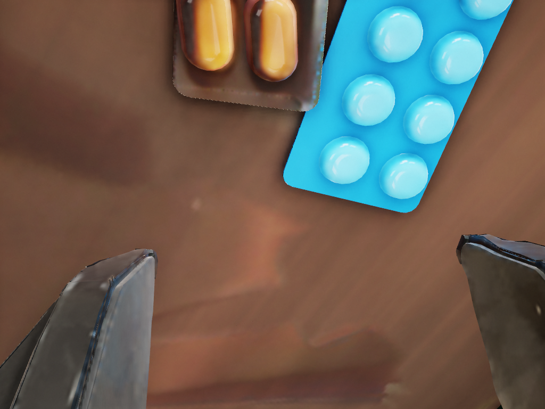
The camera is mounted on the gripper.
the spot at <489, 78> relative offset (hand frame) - 5 centimetres right, 1 centimetre up and 6 centimetres forward
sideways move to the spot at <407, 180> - 3 centimetres right
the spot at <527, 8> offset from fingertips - 6 centimetres right, 3 centimetres up and 6 centimetres forward
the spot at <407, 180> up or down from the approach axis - down
